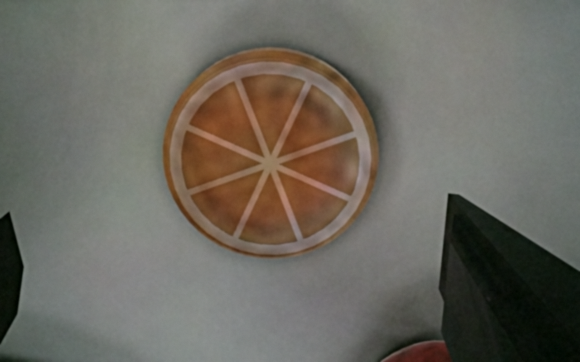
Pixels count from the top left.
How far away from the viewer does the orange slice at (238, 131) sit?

13.9 cm

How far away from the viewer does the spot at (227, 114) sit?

13.8 cm

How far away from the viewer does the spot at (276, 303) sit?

17.8 cm

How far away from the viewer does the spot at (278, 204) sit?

14.5 cm

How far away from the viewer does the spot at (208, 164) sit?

14.2 cm

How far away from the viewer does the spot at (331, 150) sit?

14.1 cm

